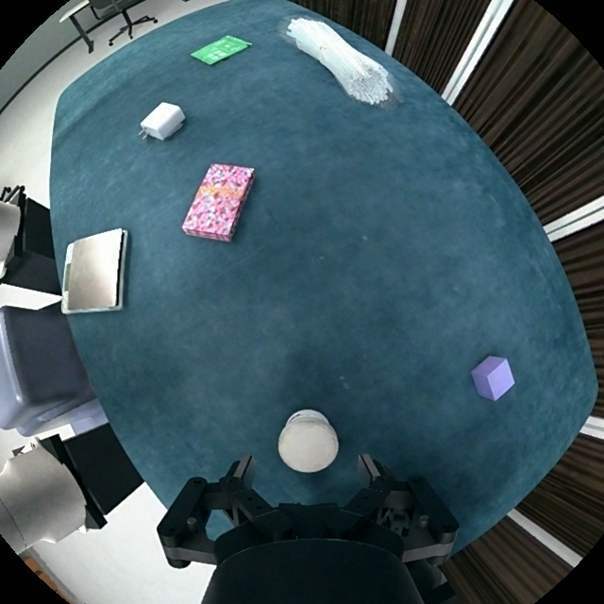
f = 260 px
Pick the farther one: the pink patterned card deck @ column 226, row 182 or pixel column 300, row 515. The pink patterned card deck @ column 226, row 182.
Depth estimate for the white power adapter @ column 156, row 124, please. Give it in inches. Roughly 11.1 inches.
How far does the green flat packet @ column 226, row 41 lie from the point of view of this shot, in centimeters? Roughly 33.9 centimeters.
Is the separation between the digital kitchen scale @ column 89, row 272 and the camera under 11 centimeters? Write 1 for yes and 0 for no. 0
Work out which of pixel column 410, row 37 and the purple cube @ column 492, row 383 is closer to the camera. The purple cube @ column 492, row 383.
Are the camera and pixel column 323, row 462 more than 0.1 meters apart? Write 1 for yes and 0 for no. 1
